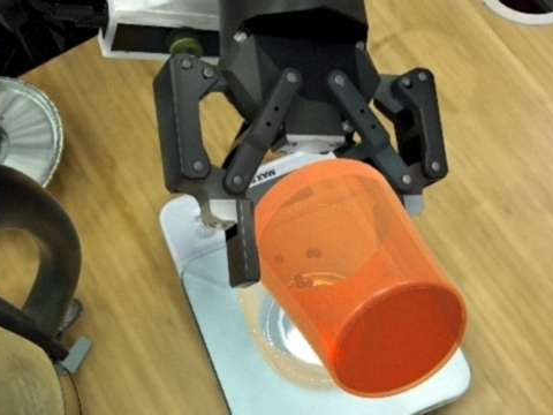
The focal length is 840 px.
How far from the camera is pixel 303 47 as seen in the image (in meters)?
0.41

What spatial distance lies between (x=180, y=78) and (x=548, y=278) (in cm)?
31.5

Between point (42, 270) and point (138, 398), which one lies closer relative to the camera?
point (42, 270)

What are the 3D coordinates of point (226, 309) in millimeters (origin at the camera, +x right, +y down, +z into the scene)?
(-32, 66, 543)

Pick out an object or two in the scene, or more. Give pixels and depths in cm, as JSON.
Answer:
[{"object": "orange cup", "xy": [313, 241], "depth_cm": 34.3}]

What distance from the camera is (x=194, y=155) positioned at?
1.207ft

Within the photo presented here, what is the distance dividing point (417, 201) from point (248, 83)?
0.333 ft

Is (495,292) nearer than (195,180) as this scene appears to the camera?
No

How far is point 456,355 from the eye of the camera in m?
0.52

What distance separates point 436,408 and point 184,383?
164 mm

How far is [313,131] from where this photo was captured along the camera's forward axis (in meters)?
0.40

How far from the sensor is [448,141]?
60.9 centimetres

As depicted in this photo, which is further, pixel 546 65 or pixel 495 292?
pixel 546 65

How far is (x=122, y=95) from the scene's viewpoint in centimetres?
64.0

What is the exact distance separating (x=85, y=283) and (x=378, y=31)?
290 mm

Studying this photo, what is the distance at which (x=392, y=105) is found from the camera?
433 millimetres

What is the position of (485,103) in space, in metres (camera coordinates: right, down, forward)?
(0.154, -0.077, 0.619)

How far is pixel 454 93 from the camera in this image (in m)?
0.62
